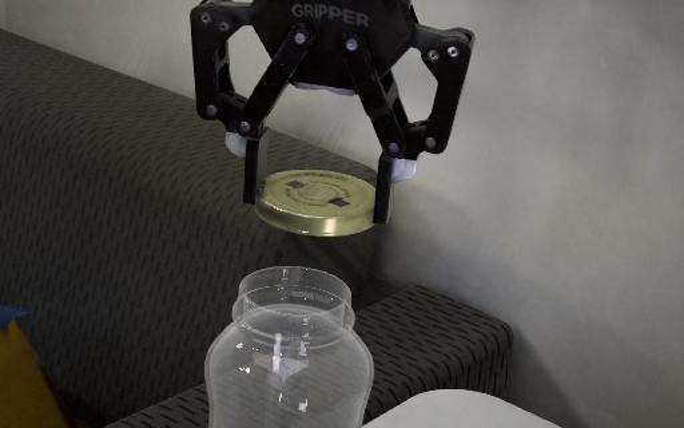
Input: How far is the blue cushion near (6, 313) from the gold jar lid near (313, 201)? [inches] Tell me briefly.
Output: Best guess: 19.1 inches.
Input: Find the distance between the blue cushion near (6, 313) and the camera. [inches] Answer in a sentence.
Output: I'd say 43.3 inches.
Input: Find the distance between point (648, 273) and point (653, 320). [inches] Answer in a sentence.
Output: It's about 1.6 inches.
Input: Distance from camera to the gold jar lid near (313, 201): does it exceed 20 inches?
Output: yes
